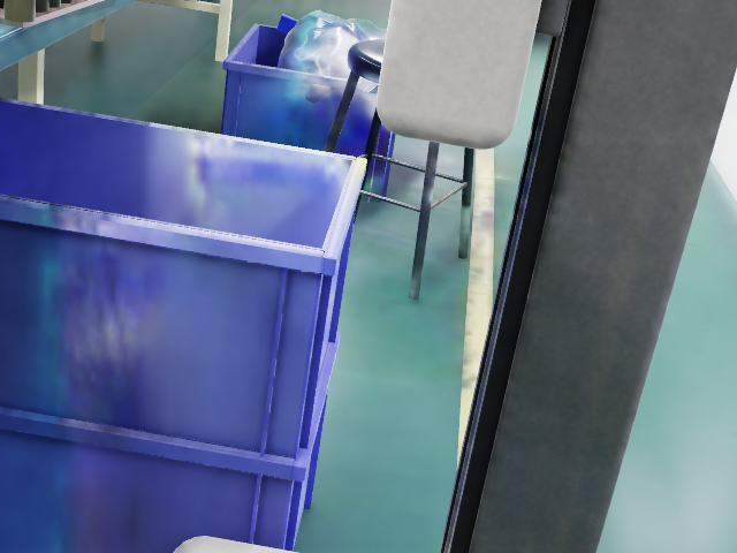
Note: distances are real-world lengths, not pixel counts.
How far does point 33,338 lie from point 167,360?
0.15 metres

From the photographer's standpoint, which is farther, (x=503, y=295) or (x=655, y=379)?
(x=655, y=379)

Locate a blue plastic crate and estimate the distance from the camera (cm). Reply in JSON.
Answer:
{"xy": [211, 327], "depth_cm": 117.8}

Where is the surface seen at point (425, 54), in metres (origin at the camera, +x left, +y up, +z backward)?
(-0.036, 0.140, -0.690)

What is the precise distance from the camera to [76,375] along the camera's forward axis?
1.22 metres

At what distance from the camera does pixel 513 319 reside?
805 millimetres

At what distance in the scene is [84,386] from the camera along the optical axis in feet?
4.01

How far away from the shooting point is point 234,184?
57.01 inches

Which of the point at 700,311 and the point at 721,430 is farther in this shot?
the point at 700,311

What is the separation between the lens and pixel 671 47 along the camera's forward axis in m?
0.71

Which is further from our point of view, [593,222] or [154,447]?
[154,447]

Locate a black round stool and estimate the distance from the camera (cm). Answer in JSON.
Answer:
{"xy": [465, 212], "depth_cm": 253.8}

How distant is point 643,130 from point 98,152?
901mm

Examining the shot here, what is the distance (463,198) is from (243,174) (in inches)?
45.30

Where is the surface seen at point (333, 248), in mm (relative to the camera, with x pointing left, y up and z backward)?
(37, 29, -1140)

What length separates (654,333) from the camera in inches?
31.07

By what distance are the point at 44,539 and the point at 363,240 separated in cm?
141.4

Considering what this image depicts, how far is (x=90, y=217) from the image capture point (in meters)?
1.12

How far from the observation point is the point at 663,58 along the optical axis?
71.1cm
